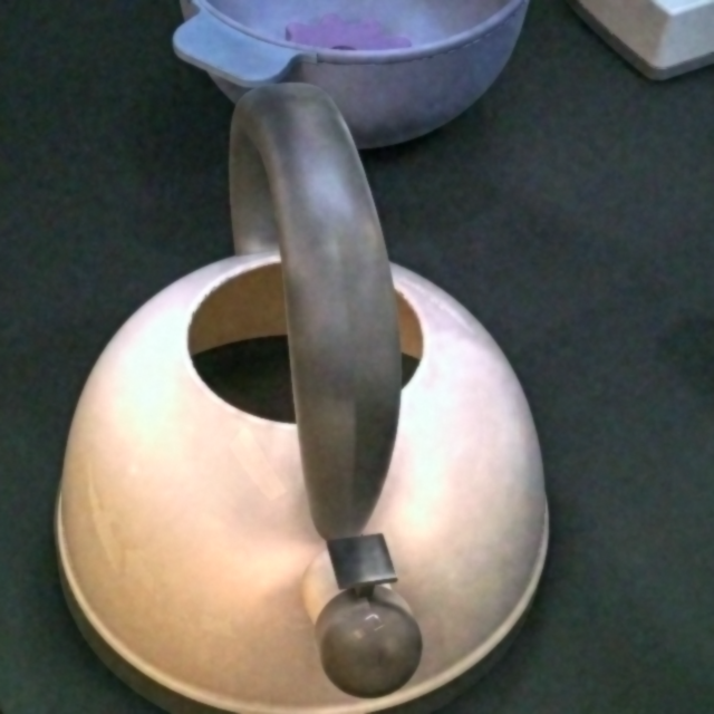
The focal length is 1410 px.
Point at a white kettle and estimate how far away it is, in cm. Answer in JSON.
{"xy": [349, 423], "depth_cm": 26.3}
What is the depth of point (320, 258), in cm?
25.9
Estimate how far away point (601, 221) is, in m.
0.462
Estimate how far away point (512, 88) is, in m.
0.514
